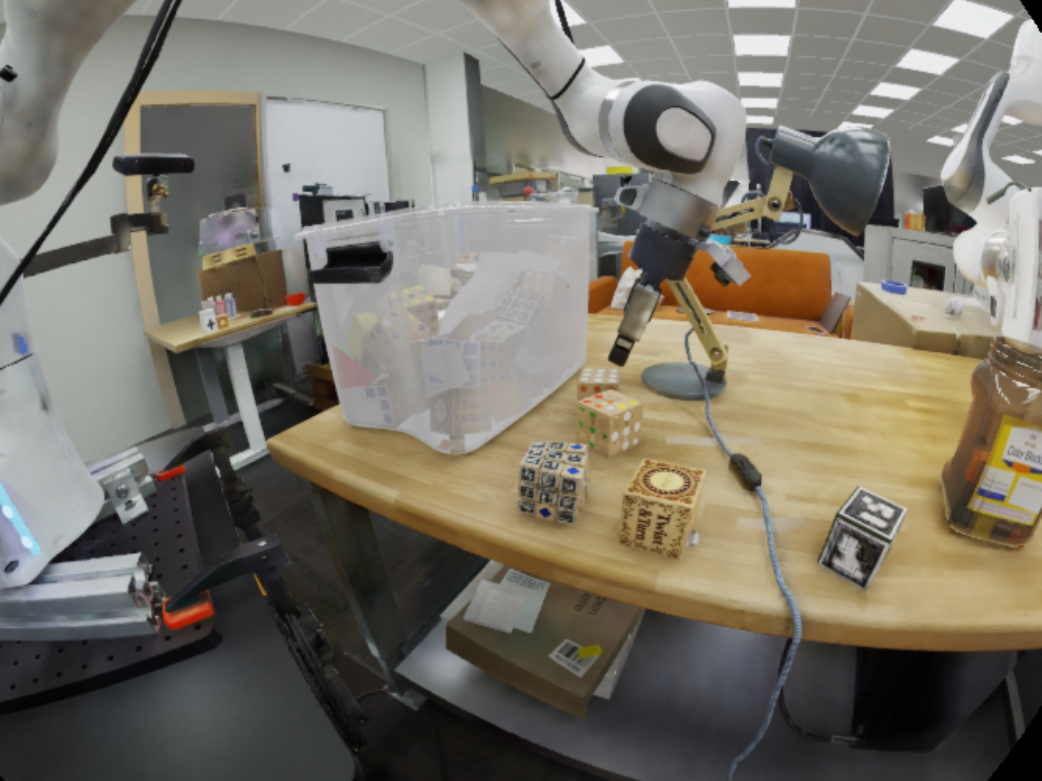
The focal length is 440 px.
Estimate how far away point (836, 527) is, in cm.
26.2
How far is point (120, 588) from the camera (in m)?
0.186
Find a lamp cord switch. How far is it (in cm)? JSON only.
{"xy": [746, 474], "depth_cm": 39.5}
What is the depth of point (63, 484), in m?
0.218
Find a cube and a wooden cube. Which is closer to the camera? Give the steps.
Cube: at (554, 485), depth ~ 37.6 cm
Wooden cube: at (607, 434), depth ~ 48.0 cm
Compare the depths: 37.6 < 48.0
Closer to the camera: cube
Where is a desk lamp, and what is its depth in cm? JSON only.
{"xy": [858, 166], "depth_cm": 36.2}
